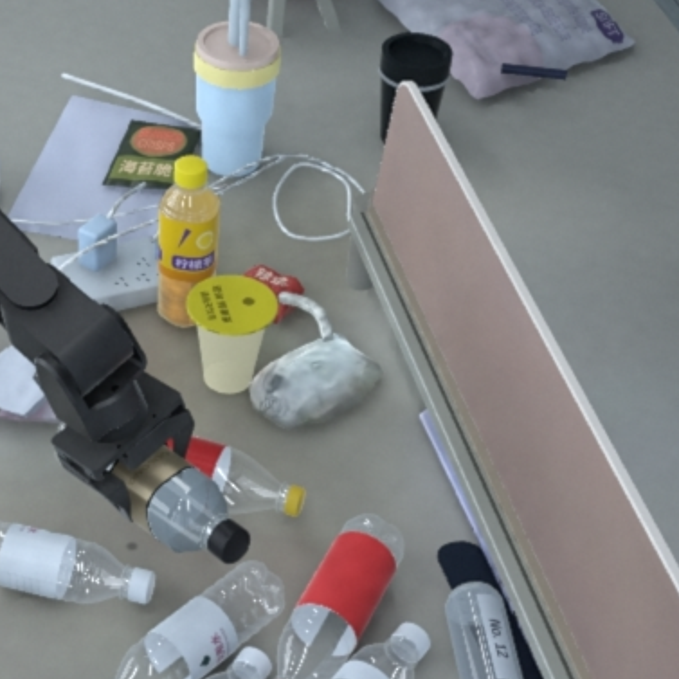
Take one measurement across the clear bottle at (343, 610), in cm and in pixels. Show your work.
Actual size ≈ 6.2 cm
Endpoints: (306, 588), (367, 624)
Size in the image = sqrt((367 - 306)^2 + (624 - 588)^2) = 71 px
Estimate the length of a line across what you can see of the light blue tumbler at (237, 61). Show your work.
Actual size ≈ 10.2 cm
Endpoints: (194, 61), (280, 61)
Size in the image = 280 - 194 = 86 px
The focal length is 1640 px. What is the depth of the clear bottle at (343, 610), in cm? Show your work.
Distance from the camera = focal length * actual size / size in the image = 1640 * 6.2 / 71 = 143.2 cm
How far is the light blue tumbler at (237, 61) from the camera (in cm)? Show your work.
Distance from the camera = focal length * actual size / size in the image = 1640 * 10.2 / 86 = 194.5 cm
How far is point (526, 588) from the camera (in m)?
1.380
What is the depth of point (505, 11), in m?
2.292
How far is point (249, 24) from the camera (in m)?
1.998
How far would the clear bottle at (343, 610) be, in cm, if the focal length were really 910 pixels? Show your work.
Distance from the camera = focal length * actual size / size in the image = 910 * 6.2 / 71 = 79.5 cm
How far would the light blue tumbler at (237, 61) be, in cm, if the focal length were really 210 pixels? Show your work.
Distance from the camera = focal length * actual size / size in the image = 210 * 10.2 / 86 = 24.9 cm
